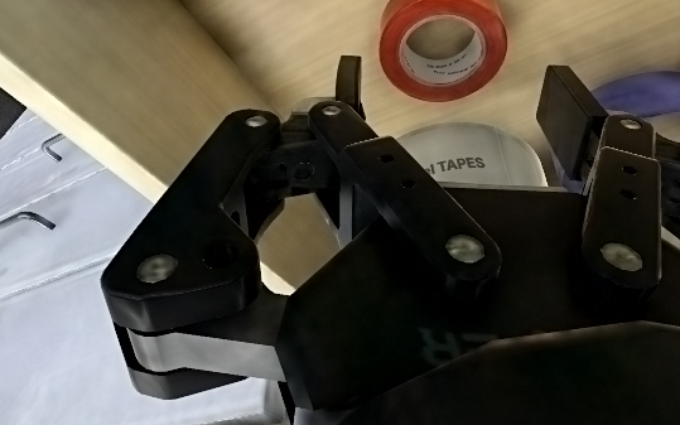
Input: please estimate depth for point column 72, row 389
Give it in cm.
Output: 35.8 cm
Input: Is the camera more than 3 cm away from point column 458, row 298?
Output: yes
Input: Which has the lower depth value, point column 3, row 402 or the drawer @ column 0, row 191?
Output: point column 3, row 402
